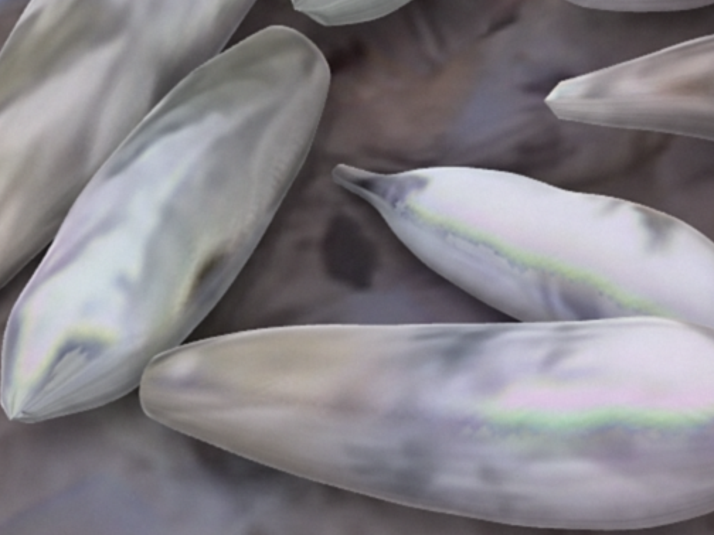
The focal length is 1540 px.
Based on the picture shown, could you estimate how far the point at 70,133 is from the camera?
0.53 meters

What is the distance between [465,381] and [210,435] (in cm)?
9.1

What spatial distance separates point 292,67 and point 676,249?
0.17 metres

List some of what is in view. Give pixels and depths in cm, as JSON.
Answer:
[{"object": "grey ear", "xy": [471, 436], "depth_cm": 40.8}, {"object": "pointed whitish ear", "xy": [503, 218], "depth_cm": 48.4}]

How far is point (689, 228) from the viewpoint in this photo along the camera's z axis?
0.47m

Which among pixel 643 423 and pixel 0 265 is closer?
pixel 643 423

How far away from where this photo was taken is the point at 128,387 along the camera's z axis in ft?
1.60

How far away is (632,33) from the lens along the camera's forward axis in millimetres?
566

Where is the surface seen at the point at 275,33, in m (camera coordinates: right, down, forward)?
(-0.030, -0.085, 0.564)

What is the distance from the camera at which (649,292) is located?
44.8 cm

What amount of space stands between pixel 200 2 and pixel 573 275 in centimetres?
18.0

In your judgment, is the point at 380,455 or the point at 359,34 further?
the point at 359,34

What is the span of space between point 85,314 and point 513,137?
6.71 inches

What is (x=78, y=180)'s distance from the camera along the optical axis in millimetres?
536

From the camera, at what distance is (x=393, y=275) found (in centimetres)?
51.7

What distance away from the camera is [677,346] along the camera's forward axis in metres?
0.40

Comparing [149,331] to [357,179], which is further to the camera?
[357,179]

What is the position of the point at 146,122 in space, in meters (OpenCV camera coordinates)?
(-0.071, -0.049, 0.522)
